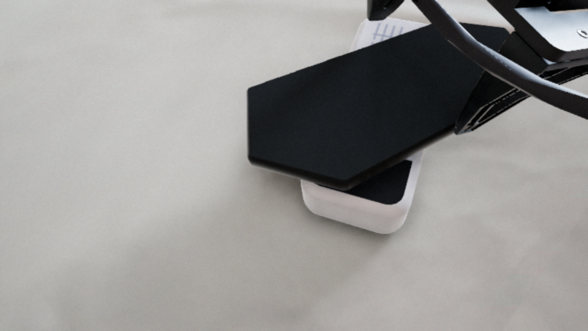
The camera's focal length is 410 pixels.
camera range to the white rounded block at pixel column 383, row 194:
9.3 in
distance from camera to the point at column 431, row 57:
10.6 in
depth to the point at column 338, row 76:
10.6 in
